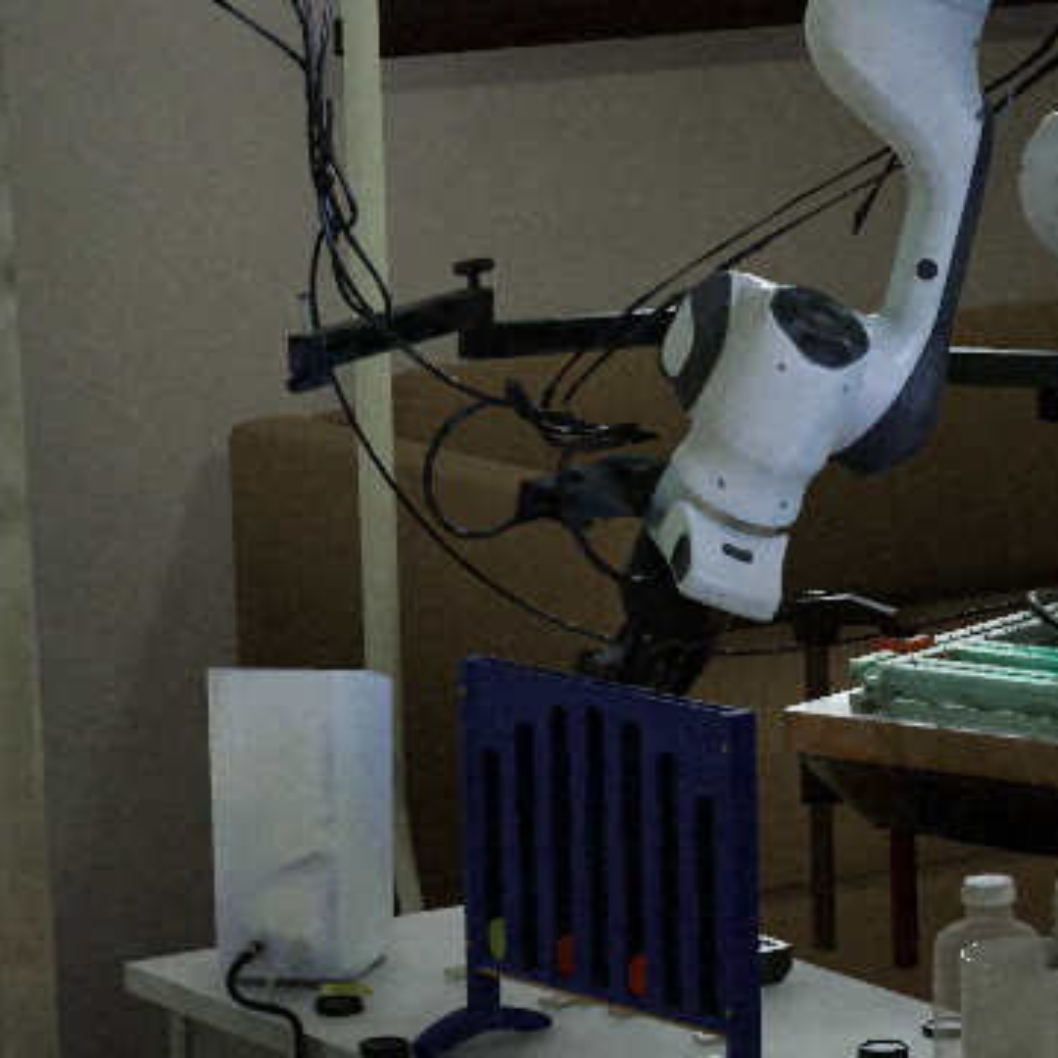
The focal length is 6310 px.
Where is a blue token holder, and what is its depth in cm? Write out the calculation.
Location: (548, 824)
Edges: (586, 1001), (589, 679)
Size in the image = sqrt((589 - 586)^2 + (1001 - 679)^2) = 322 px
Real size ≈ 20.2 cm
Depth = focal length * real size / size in the image = 6310 * 20.2 / 322 = 395.8 cm
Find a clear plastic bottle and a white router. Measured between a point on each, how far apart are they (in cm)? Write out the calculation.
Clear plastic bottle: at (980, 985), depth ≈ 346.9 cm
White router: at (339, 871), depth ≈ 408.2 cm
Difference in the image plane ≈ 37.1 cm
Depth difference = 408.2 - 346.9 = 61.3 cm
Straight-line distance = sqrt(difference in the image plane^2 + depth difference^2) = sqrt(37.1^2 + 61.3^2) = 71.7 cm
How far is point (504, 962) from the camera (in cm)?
392.1
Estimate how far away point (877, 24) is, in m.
3.960
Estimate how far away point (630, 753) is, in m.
3.816
